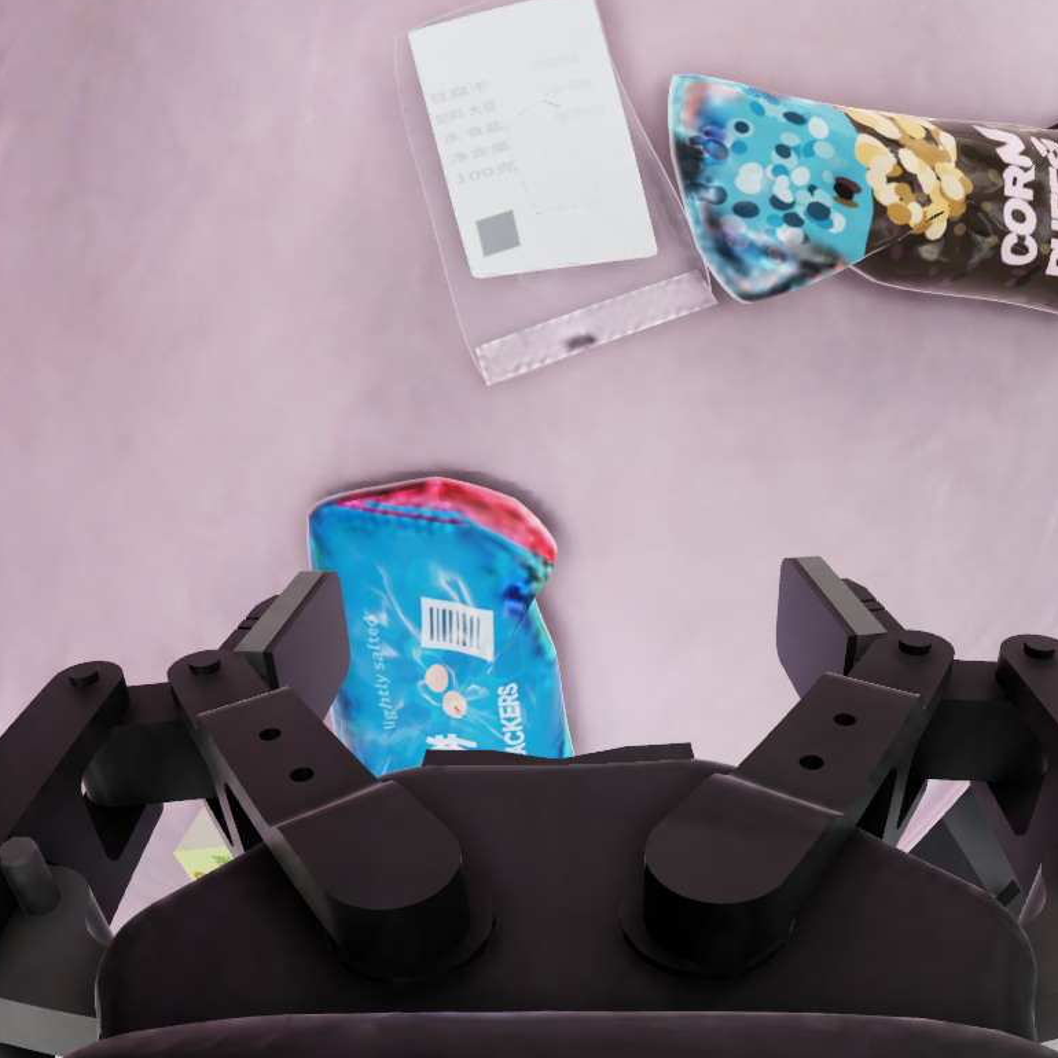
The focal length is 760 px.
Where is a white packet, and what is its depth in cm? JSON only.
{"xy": [514, 215], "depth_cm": 26.8}
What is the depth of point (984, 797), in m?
0.093
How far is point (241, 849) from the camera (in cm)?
7.9
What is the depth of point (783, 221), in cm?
26.3
